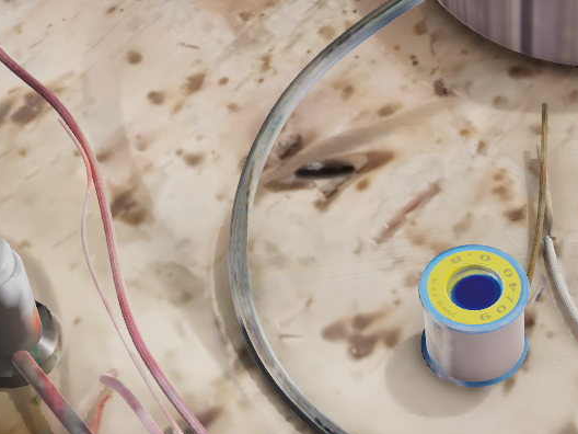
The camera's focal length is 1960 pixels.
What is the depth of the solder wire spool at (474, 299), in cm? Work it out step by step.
True size: about 6.4 cm
Edge pixels: (474, 244), (474, 386)
Apparent size = 386 - 244 = 142 px
Depth = focal length * true size / apparent size = 1960 * 6.4 / 142 = 88.3 cm
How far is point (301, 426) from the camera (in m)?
0.869
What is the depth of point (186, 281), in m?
0.914
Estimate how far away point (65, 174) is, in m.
0.950
